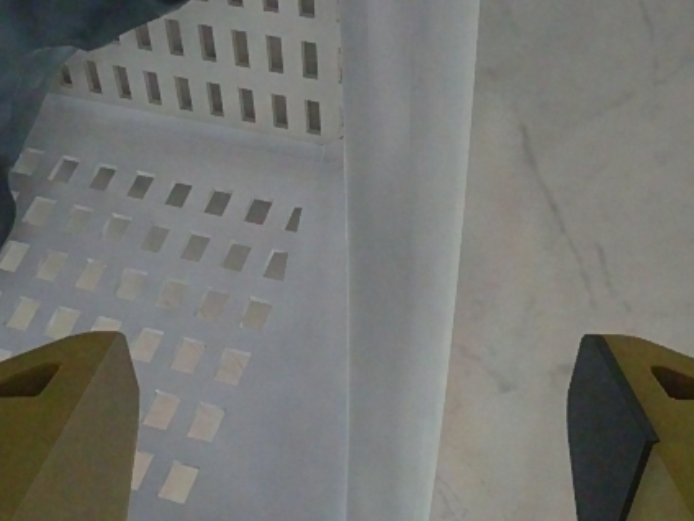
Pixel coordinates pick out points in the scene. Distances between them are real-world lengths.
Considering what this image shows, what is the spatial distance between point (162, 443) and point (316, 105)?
0.09m

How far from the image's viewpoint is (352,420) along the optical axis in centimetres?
13.8

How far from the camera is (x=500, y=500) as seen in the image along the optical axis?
1.055 feet

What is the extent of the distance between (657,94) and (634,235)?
4.0cm

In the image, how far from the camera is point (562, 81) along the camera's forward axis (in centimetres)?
20.9

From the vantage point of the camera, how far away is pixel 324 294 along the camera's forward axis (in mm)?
218

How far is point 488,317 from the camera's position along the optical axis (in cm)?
26.5

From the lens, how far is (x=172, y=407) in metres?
0.35

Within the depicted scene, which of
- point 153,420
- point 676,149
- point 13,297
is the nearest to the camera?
point 676,149

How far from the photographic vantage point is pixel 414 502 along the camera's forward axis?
147mm

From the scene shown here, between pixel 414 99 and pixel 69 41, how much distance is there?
0.380 ft

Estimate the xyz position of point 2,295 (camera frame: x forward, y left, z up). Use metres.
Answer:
(0.232, 0.084, -0.009)

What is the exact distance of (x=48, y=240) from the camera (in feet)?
0.79

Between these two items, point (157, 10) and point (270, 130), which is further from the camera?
point (270, 130)

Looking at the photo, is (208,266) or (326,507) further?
(208,266)

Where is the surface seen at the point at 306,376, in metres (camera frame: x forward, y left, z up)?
(0.208, 0.009, -0.025)

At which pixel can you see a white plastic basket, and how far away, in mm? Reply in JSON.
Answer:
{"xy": [385, 272], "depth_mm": 114}

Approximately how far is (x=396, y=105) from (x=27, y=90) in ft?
0.47
